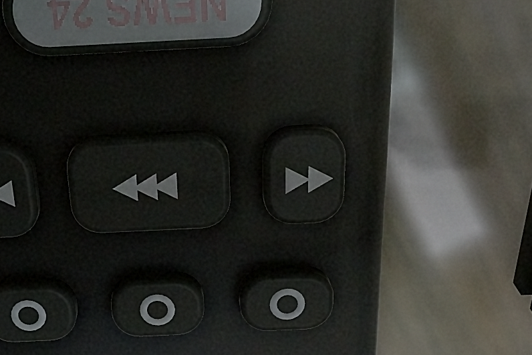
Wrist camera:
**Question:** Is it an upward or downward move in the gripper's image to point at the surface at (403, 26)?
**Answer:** The gripper should go up.

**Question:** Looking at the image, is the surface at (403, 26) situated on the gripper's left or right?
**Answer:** Right for the surface at (403, 26).

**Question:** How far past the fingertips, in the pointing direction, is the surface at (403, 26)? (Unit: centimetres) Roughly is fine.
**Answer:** Something like 2 centimeters.

